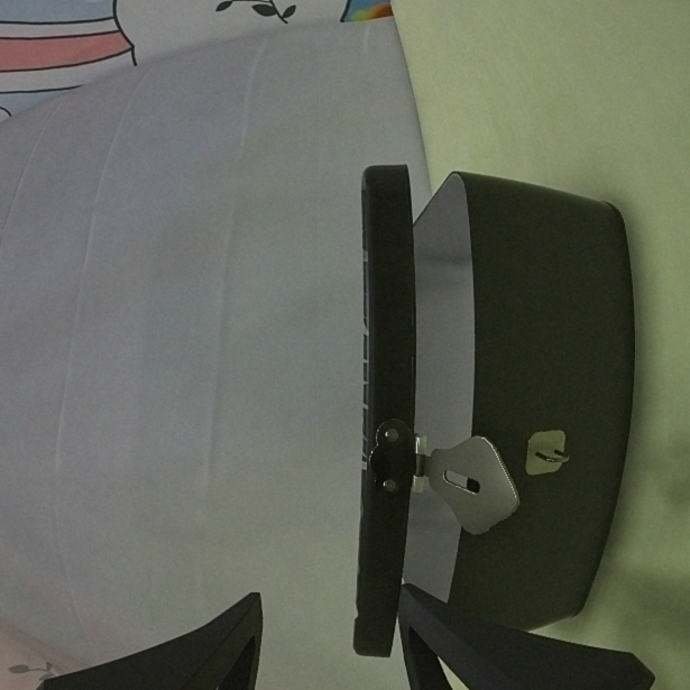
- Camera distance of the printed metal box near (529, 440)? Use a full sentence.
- The distance from the camera to the printed metal box near (529, 440) is 90mm.
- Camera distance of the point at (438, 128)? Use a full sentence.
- The distance from the camera to the point at (438, 128) is 279mm.
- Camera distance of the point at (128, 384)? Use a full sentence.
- The distance from the camera to the point at (128, 384) is 312mm.
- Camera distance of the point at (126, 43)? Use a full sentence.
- The distance from the camera to the point at (126, 43) is 354mm.
